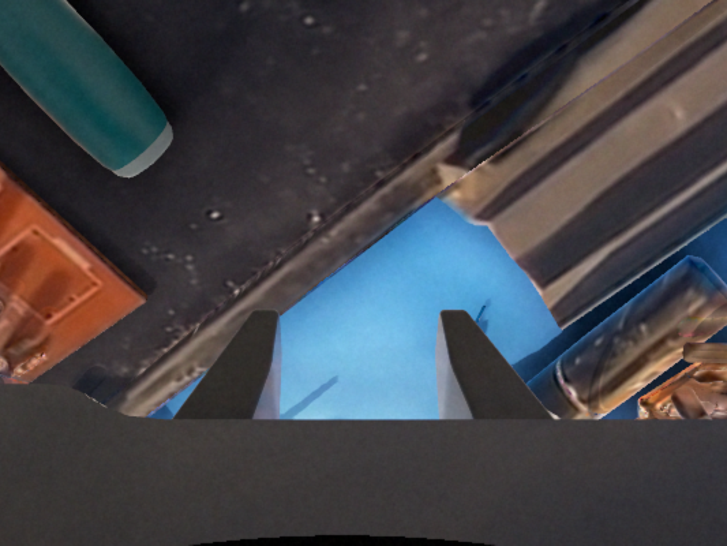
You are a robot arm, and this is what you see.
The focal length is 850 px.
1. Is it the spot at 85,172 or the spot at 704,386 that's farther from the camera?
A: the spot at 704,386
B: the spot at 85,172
A
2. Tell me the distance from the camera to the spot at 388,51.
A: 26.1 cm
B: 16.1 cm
B
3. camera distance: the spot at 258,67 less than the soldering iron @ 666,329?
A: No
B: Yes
B
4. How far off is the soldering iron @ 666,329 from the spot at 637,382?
1.5 cm
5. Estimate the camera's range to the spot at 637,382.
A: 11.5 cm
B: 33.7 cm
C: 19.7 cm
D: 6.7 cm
C
